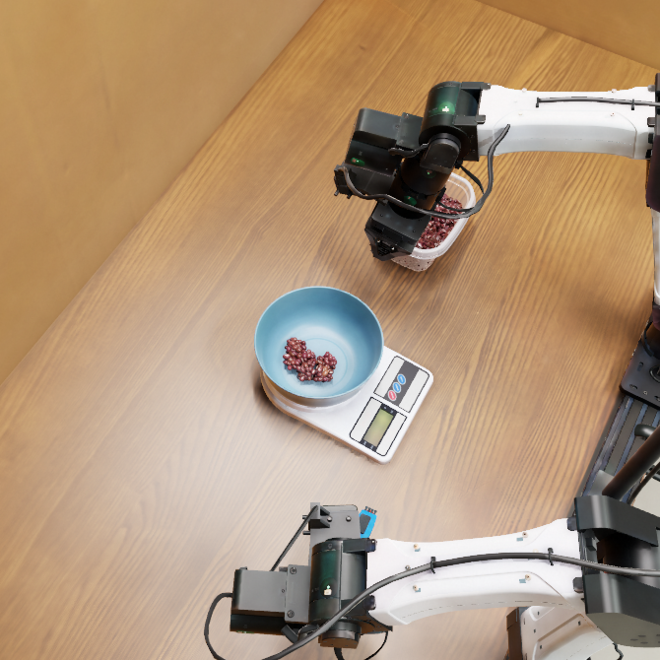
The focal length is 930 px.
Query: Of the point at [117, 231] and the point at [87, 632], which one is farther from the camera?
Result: the point at [117, 231]
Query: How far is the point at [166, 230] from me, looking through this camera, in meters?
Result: 1.42 meters
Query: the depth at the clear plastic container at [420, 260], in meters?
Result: 1.36 meters
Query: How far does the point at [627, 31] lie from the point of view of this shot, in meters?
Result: 1.61 meters
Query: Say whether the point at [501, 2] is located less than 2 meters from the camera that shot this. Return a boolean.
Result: true
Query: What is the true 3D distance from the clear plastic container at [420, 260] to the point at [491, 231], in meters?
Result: 0.15 meters
